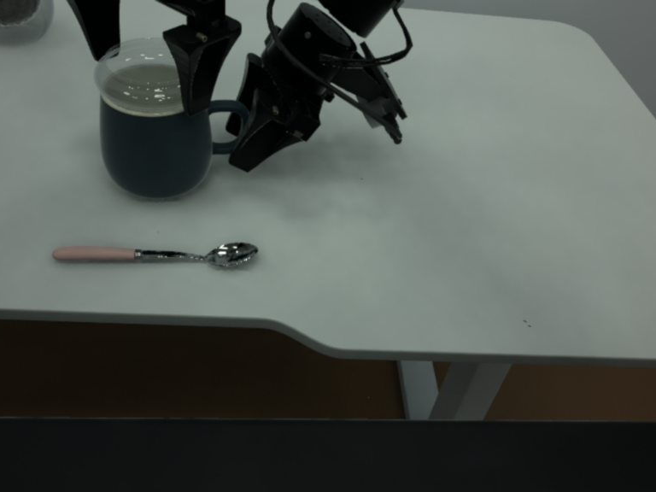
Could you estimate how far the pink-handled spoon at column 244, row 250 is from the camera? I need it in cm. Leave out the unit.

50.0

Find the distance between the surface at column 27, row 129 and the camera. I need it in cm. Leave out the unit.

59.3

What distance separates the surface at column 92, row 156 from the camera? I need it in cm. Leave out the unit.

57.5

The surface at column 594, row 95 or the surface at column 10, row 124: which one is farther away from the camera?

surface at column 594, row 95

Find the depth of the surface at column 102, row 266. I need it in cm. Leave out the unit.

48.0

